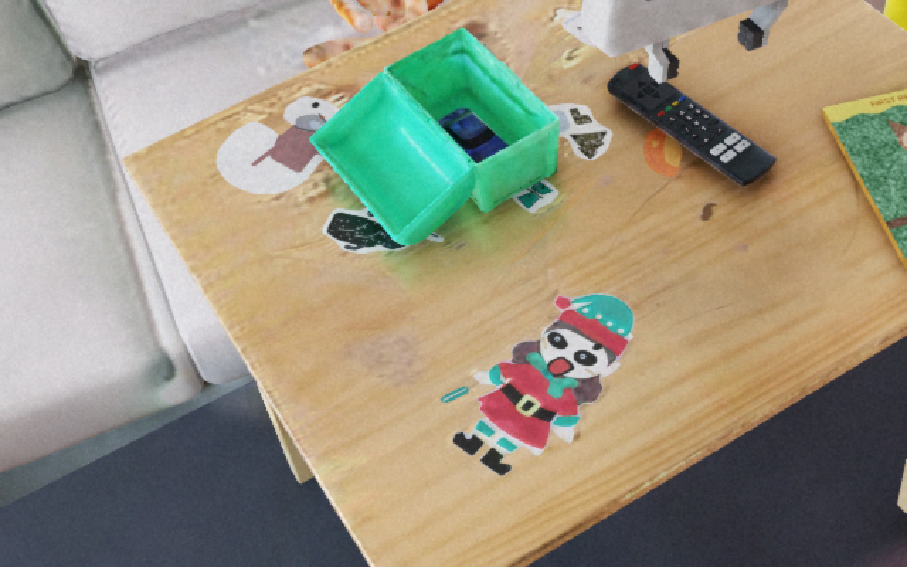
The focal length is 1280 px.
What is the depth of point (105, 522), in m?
1.426
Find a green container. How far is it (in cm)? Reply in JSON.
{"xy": [425, 160], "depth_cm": 99.7}
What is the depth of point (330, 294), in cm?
95.9
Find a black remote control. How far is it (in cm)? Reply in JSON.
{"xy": [665, 105], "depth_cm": 101.6}
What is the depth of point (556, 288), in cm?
93.6
